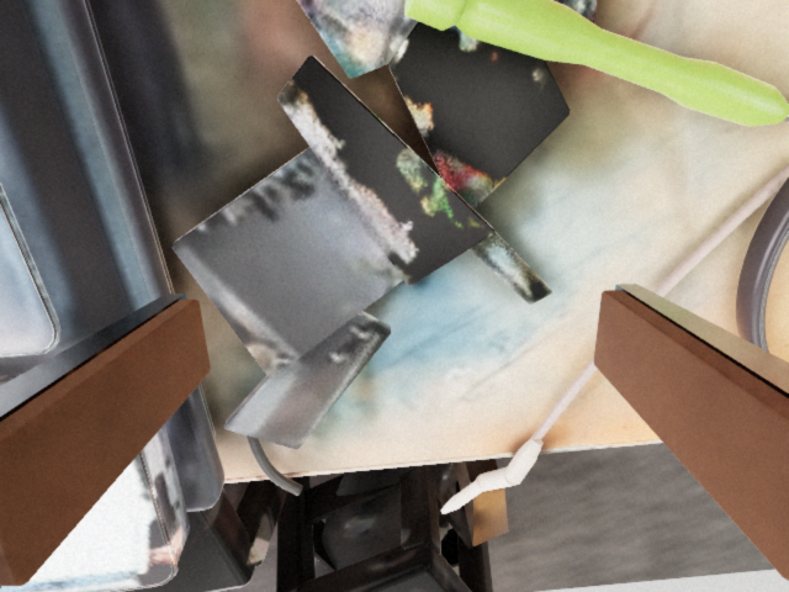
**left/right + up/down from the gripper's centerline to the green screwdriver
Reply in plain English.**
Correction is 2.9 in to the right and 2.0 in up.

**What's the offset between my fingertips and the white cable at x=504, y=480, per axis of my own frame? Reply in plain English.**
1.8 in to the right, 4.1 in down and 3.2 in forward from the fingertips.

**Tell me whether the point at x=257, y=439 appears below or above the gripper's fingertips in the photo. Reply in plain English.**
In the photo, the point at x=257, y=439 is below the gripper's fingertips.

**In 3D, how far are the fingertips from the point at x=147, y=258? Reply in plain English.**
That's about 3.0 in.

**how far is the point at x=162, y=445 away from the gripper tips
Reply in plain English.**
3.7 in in a straight line.

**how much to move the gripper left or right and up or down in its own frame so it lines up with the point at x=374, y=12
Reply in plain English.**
The alignment correction needed for the point at x=374, y=12 in the gripper frame is 0.3 in to the left and 2.6 in up.

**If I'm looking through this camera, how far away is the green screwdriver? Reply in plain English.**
The green screwdriver sits about 4.6 in away.

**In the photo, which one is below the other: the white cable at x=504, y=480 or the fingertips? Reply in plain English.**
In the photo, the white cable at x=504, y=480 is below the fingertips.

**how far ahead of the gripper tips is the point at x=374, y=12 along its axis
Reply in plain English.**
2.0 in.

